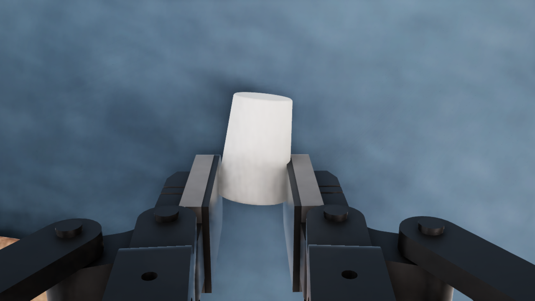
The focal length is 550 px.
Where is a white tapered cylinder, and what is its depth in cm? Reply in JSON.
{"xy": [243, 153], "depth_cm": 14.1}
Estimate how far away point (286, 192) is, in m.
0.15
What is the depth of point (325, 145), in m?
0.18
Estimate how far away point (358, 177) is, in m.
0.18
